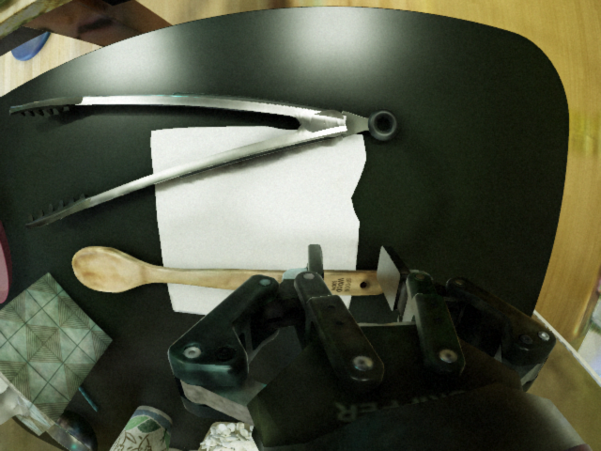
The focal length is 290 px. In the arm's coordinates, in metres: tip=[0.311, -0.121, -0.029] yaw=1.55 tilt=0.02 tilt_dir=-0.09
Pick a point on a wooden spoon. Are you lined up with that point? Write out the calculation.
Wooden spoon: at (112, 269)
Spot straight below the gripper: (336, 226)
Error right in the image ≈ -0.205 m
Error up in the image ≈ -0.049 m
Image right, in the arm's axes = (cos(yaw), sin(yaw)) = (cos(1.55), sin(1.55)) = (0.021, 1.000)
Image up, in the arm's axes = (-sin(yaw), cos(yaw)) = (-1.000, 0.021)
Move = error right × image right + error up × image up = -0.205 × (0.021, 1.000) + (-0.049) × (-1.000, 0.021) = (0.045, -0.206) m
Target = tip + move = (0.311, -0.121) + (0.045, -0.206) = (0.356, -0.327) m
Length of the move = √(0.045² + (-0.206)²) = 0.211 m
Lined up (within 0.02 m)? 0.211 ≥ 0.02, so no
